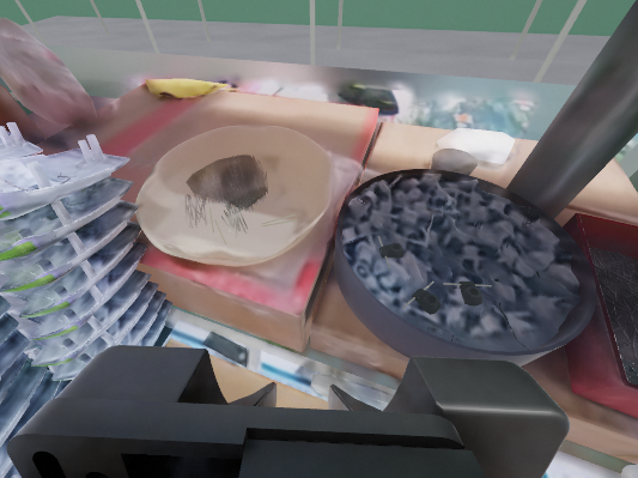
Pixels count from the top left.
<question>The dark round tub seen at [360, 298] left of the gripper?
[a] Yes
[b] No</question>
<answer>b</answer>
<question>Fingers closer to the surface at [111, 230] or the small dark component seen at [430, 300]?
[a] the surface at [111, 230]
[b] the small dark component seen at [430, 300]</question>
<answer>b</answer>
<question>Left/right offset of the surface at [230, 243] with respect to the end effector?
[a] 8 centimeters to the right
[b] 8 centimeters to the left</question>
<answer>b</answer>
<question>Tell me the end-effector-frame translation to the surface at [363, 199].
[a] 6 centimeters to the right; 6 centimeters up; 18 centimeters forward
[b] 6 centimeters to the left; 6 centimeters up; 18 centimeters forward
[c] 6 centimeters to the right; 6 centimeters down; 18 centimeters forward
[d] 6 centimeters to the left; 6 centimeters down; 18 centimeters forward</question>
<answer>a</answer>
